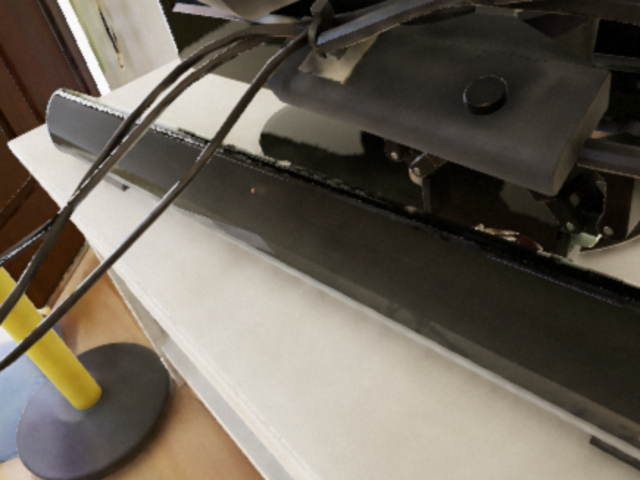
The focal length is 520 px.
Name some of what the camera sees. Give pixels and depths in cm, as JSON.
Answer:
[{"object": "post", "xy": [130, 385], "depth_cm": 110.5}, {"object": "black soundbar", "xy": [578, 342], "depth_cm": 25.1}]

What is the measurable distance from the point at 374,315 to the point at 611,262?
0.173 meters

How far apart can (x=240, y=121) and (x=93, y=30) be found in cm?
127.7

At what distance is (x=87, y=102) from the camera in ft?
1.918

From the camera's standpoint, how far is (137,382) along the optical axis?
1.112 meters

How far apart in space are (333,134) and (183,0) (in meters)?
0.263

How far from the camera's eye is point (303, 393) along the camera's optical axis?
334 mm

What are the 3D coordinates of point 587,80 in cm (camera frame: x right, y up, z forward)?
(7.9, 4.7, 16.5)

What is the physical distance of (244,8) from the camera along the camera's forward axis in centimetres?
12.3

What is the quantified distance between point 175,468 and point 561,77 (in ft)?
3.372

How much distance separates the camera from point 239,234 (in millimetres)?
417

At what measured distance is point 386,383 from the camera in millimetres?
330

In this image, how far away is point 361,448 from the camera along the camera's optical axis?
11.75 inches

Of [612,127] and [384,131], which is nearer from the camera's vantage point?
[384,131]

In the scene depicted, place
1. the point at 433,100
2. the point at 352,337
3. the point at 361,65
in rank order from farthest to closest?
1. the point at 352,337
2. the point at 361,65
3. the point at 433,100

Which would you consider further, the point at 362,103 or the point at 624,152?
the point at 362,103

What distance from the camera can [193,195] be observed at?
0.447m

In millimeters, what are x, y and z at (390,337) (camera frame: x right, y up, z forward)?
(48, -68, 358)
